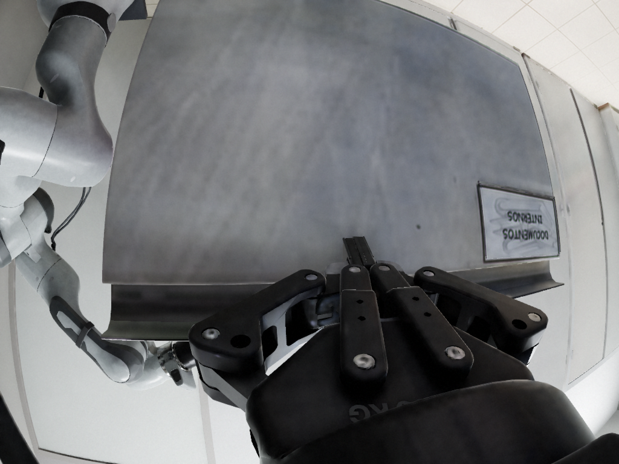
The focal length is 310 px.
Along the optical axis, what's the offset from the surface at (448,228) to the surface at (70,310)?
Approximately 26.9 centimetres.

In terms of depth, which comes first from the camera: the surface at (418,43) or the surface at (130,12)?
The surface at (418,43) is in front.

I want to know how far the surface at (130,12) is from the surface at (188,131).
My estimate is 55.1 centimetres.

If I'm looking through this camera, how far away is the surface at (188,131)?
17.4 centimetres or so.

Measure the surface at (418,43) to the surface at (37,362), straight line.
About 152.9 centimetres, straight-line.

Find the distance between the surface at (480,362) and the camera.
Estimated at 7.4 centimetres.

